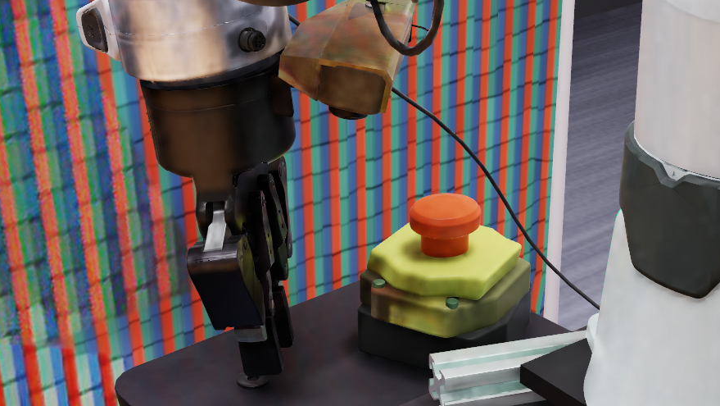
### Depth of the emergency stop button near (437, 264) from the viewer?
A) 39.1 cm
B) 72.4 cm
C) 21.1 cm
B)

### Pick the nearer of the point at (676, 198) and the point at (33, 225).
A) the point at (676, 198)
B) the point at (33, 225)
A)

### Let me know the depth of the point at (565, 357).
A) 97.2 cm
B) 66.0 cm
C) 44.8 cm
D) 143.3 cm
B)

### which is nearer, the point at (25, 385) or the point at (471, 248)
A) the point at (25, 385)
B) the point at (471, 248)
B)

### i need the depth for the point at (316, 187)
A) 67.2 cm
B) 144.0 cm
B)

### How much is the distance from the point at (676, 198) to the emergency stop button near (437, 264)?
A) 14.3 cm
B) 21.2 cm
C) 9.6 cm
B)

